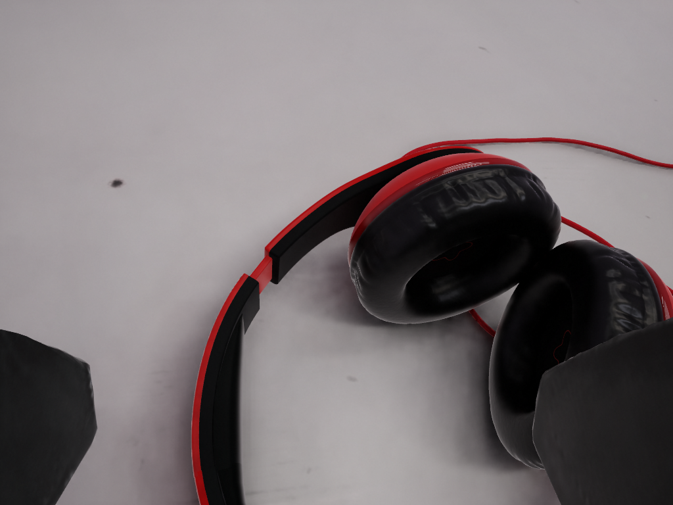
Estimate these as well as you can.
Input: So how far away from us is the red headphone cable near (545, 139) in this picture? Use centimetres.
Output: Maybe 36.3 cm.
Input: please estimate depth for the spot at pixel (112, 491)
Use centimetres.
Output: 18.3 cm from the camera.
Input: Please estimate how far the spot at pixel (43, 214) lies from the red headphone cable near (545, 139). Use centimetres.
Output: The distance is about 31.5 cm.
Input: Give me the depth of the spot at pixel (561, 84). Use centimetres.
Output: Somewhere near 41.8 cm.
